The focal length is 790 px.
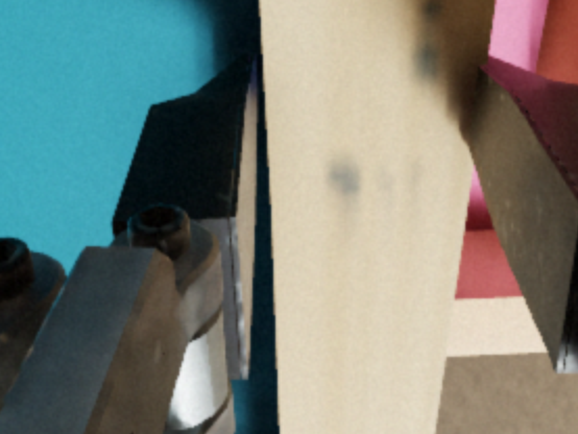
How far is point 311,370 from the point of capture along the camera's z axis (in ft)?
0.49

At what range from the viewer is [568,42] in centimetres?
23.1

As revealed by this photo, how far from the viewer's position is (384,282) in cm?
13.8

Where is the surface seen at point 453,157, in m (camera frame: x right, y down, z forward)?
(0.025, -0.009, 0.122)

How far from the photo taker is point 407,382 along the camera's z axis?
0.519 ft

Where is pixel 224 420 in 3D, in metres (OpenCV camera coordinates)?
(-0.006, 0.019, 0.077)

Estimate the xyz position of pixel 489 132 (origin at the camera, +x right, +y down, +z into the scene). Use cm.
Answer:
(2.7, -1.2, 10.7)

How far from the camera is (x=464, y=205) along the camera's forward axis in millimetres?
130

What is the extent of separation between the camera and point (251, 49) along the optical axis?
0.447 ft

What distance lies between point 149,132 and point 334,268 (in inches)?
2.08

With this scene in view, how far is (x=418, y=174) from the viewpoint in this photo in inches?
4.84

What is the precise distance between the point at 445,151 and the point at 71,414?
87 mm

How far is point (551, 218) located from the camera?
0.274 ft

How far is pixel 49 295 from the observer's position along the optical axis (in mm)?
64
